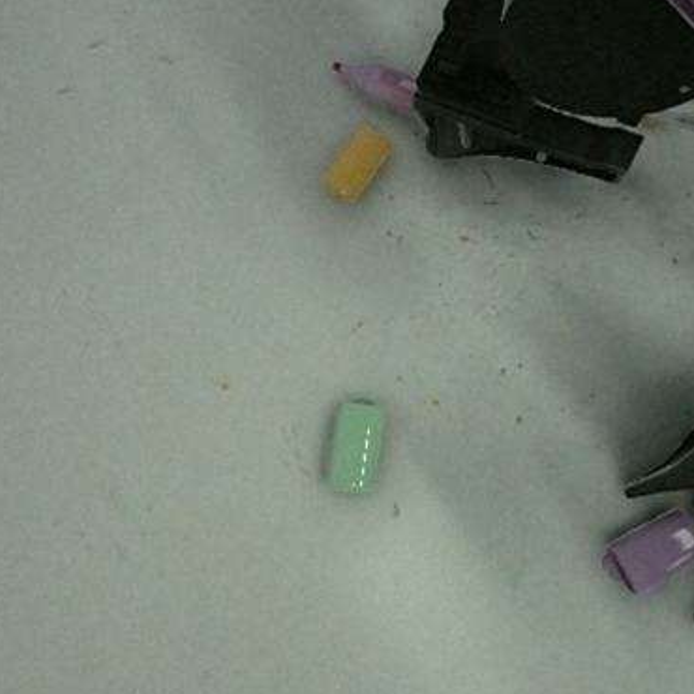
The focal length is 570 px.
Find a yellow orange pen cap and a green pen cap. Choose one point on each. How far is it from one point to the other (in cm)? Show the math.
Yellow orange pen cap: pixel (370, 147), depth ~ 32.1 cm
Green pen cap: pixel (344, 452), depth ~ 27.2 cm
Gap across the image ~ 16.0 cm
Depth gap = 32.1 - 27.2 = 4.9 cm
Total distance = sqrt(gap across the image**2 + depth gap**2) = sqrt(16.0**2 + 4.9**2) = 16.7 cm
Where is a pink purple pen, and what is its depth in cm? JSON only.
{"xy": [398, 92], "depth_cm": 33.5}
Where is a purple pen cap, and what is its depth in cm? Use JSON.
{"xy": [621, 561], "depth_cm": 25.8}
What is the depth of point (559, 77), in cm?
15.1
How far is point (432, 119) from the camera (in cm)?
29.2
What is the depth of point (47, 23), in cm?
37.0
